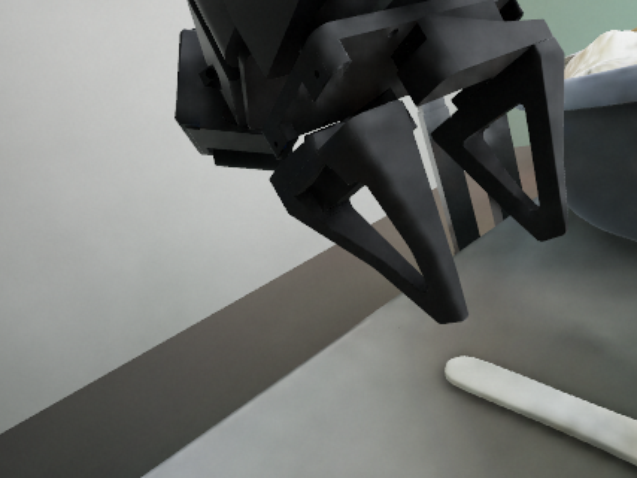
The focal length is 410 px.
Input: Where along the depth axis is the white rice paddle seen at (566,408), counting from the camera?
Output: I'd estimate 210 millimetres.
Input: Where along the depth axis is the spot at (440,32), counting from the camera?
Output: I'd estimate 134 millimetres.
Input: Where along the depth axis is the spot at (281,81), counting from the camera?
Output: I'd estimate 268 millimetres.
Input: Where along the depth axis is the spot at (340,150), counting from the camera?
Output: I'd estimate 119 millimetres.
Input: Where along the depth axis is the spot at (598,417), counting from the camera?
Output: I'd estimate 198 millimetres.
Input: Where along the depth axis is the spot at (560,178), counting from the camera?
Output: I'd estimate 166 millimetres.
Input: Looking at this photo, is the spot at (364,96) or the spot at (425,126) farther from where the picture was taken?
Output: Looks like the spot at (425,126).
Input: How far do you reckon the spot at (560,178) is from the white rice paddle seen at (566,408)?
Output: Best guess: 127 millimetres.
